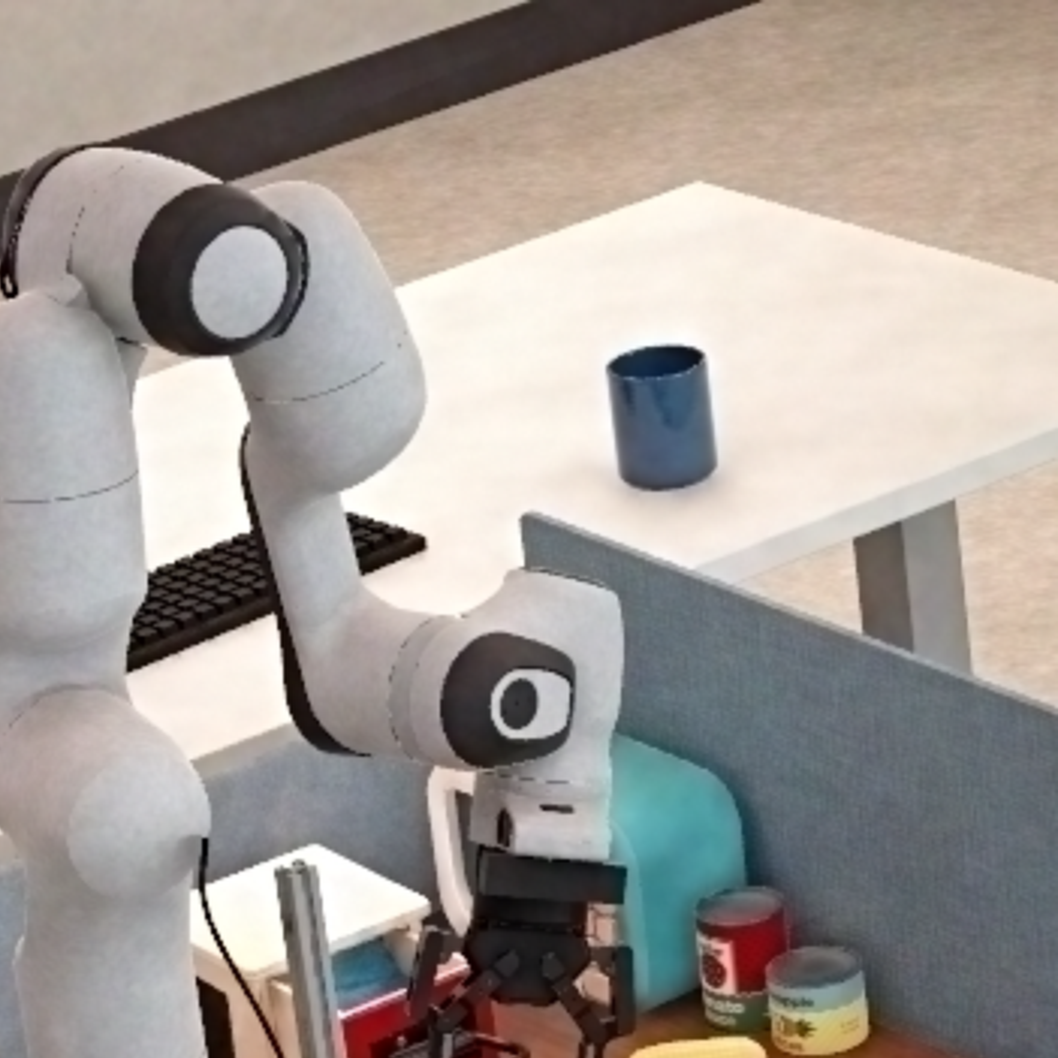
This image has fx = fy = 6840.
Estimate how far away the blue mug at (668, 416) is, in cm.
531.3
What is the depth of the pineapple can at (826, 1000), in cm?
444.2
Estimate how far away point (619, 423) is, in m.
5.367
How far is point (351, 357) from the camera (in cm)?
414.6
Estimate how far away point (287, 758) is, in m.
4.782
